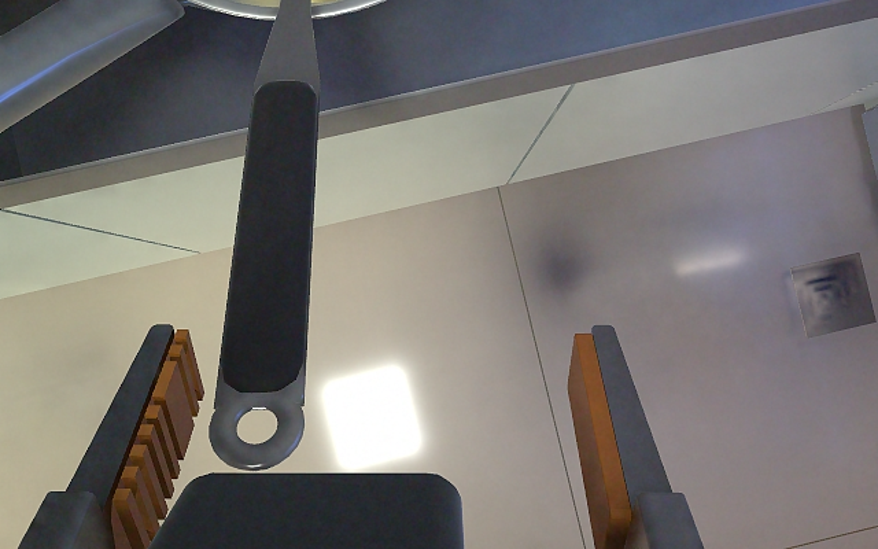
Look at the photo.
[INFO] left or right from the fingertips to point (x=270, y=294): left
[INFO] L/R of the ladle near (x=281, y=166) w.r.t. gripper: left
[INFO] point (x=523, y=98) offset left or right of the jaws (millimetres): right 68
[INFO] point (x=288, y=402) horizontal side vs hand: left
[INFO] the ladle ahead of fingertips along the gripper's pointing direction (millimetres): 89
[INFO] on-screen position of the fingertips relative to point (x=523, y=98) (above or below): below
